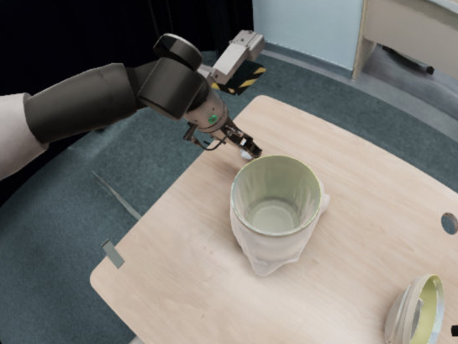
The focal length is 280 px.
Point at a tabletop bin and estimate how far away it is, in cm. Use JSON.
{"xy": [289, 212], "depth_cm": 49.2}
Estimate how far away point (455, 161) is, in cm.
102.9
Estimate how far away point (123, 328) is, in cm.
100.1
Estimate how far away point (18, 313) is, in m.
1.110
